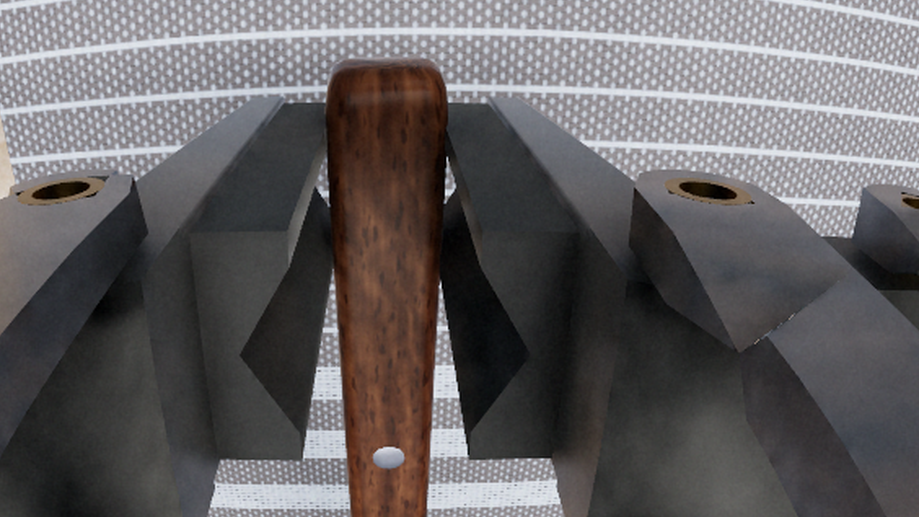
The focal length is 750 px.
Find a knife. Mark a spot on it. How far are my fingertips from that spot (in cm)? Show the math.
Where the fingertips would meet: pixel (385, 175), depth ≈ 10.7 cm
Knife: pixel (383, 320), depth ≈ 10.4 cm
Forward = object depth − fingertip depth = 10.4 − 10.7 = -0.3 cm
Right of the fingertips ≈ 0.0 cm
Down from the fingertips ≈ 2.1 cm
Total distance = √(forward² + right² + down²) = √((-0.3)² + 0.0² + 2.1²) = 2.1 cm
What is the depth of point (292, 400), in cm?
6.5
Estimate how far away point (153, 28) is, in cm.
14.9
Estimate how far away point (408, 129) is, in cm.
8.8
